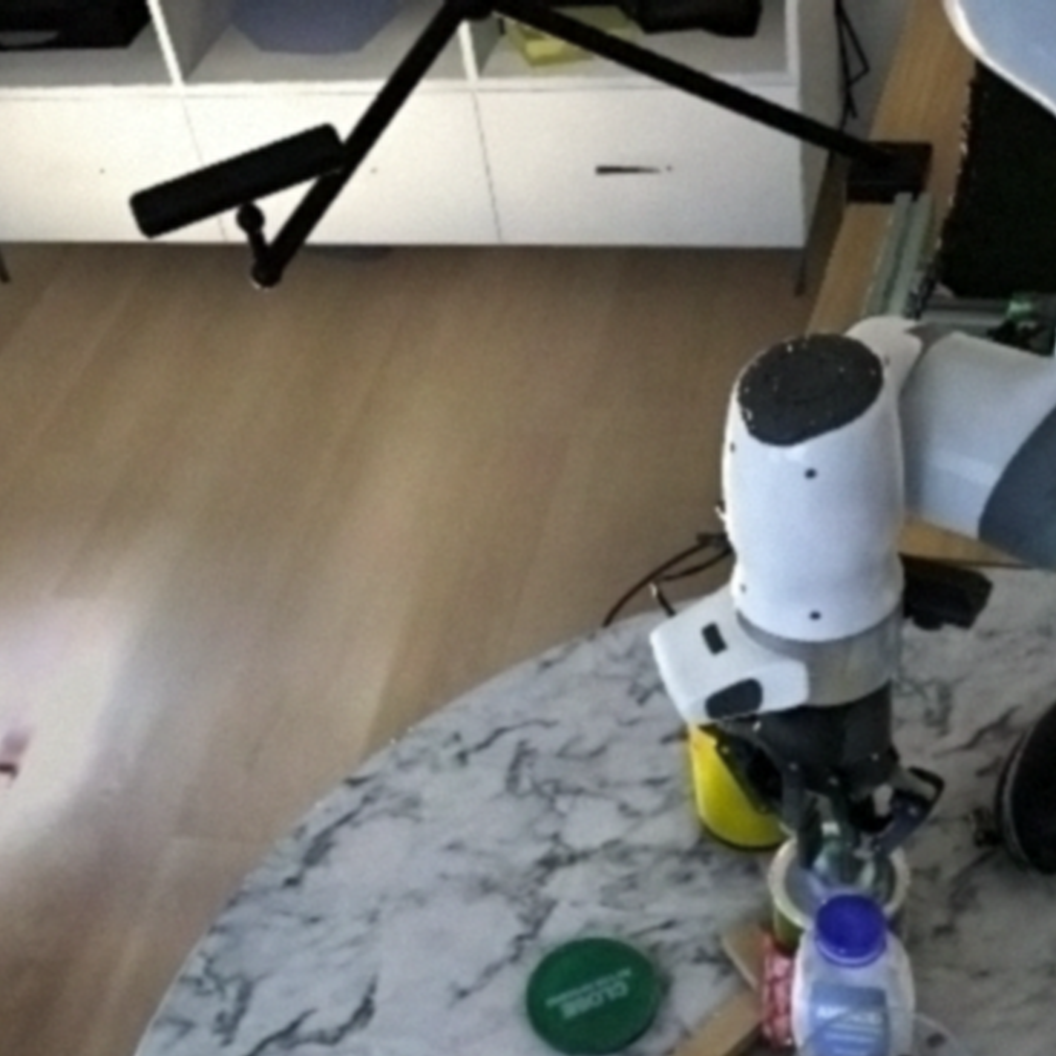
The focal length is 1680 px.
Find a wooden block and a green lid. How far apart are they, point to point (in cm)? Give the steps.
Wooden block: at (738, 1037), depth ~ 102.9 cm
Green lid: at (597, 973), depth ~ 108.5 cm
Difference in the image plane ~ 8.9 cm
Depth difference = 108.5 - 102.9 = 5.6 cm
Total distance = sqrt(difference in the image plane**2 + depth difference**2) = sqrt(8.9**2 + 5.6**2) = 10.5 cm
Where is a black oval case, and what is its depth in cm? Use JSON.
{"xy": [1040, 835], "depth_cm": 106.0}
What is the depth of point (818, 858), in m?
1.067
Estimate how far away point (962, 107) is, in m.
1.819
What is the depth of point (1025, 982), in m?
1.042
